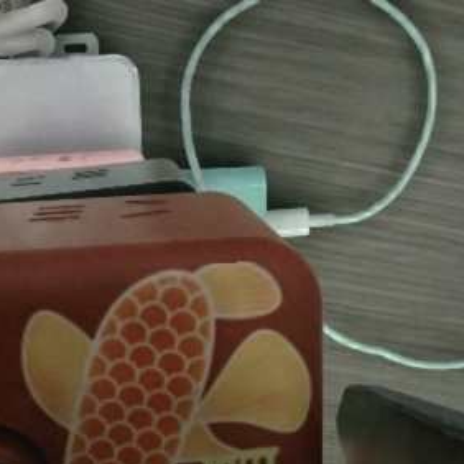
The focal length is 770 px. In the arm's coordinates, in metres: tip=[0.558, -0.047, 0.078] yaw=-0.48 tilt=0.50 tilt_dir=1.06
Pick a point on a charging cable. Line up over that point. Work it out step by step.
Charging cable: at (420, 38)
Where the gripper would land: (111, 334)
Error right in the picture: about 0.106 m
Error up in the picture: about 0.064 m
Picture right, in the arm's axes = (cos(yaw), sin(yaw)) = (cos(-0.48), sin(-0.48)) = (0.887, -0.462)
Picture up, in the arm's axes = (-sin(yaw), cos(yaw)) = (0.462, 0.887)
Move = error right * picture right + error up * picture up = 0.106 * (0.887, -0.462) + 0.064 * (0.462, 0.887) = (0.124, 0.008) m
New position = tip + move = (0.558, -0.047) + (0.124, 0.008) = (0.682, -0.039) m
Distance to move = sqrt(0.124^2 + 0.008^2) = 0.124 m
Already lined up (within 0.02 m)? 0.124 >= 0.02, so no
